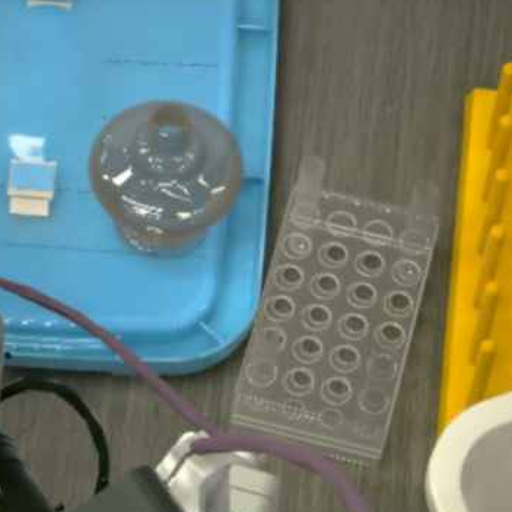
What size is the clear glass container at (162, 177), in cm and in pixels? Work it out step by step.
Physical size ≈ 7.8 cm
Edges: (115, 229), (211, 115)
Size in pixels = √((211 − 115)² + (229 − 115)²) = 149 px
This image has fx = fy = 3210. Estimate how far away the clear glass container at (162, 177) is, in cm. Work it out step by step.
Depth = focal length × physical size ÷ size in pixels = 3210 × 7.8 ÷ 149 = 168.0 cm
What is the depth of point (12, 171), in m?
1.64
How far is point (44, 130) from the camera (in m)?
1.65
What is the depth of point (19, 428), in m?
1.58
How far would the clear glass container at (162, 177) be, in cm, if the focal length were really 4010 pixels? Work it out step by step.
Depth = focal length × physical size ÷ size in pixels = 4010 × 7.8 ÷ 149 = 209.9 cm
